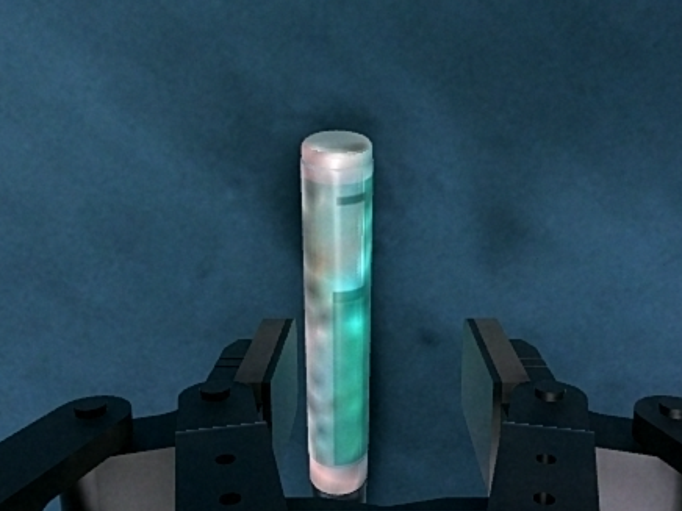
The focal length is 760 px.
The Euclidean distance from the teal marker at pixel [348, 402] to the spot at [215, 313] measures 4.3 cm.
From the viewpoint of this photo, the teal marker at pixel [348, 402] is 19.9 cm away.
In camera coordinates, the spot at [349, 413] has a depth of 20.0 cm.
Measured from the camera, the closer of the spot at [274, 411] and the spot at [656, 169] is the spot at [274, 411].
The estimated depth of the spot at [144, 447] from the camera is 11.9 cm.
